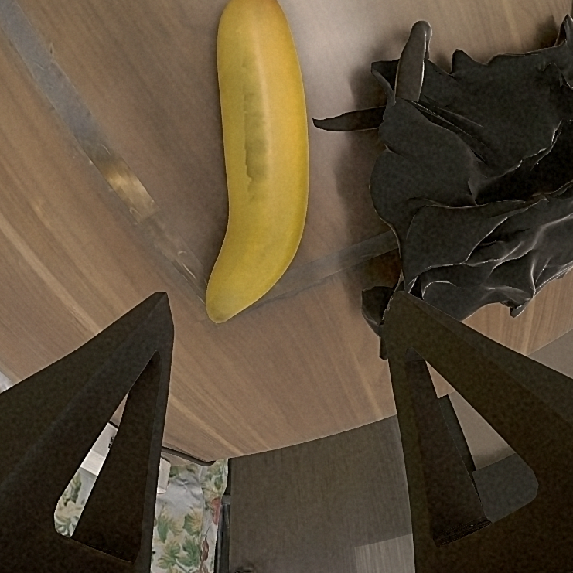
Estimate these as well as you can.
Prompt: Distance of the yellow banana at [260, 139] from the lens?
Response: About 0.127 m

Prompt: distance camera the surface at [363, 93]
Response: About 0.147 m

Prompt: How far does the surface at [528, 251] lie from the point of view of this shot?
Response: About 0.139 m

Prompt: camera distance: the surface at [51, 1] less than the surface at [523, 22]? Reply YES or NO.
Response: YES

